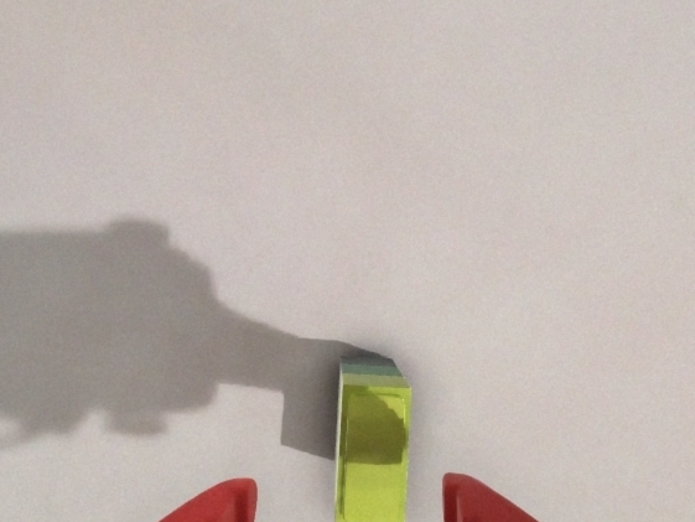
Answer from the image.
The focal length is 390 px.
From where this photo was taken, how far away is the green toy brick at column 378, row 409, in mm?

88 millimetres

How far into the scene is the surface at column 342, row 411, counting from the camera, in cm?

8.9 centimetres

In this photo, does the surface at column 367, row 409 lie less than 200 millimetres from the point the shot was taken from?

yes

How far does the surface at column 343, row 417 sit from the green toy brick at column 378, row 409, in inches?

0.3 inches

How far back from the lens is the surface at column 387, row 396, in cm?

8.8 centimetres

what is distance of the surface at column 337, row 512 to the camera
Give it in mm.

89 millimetres

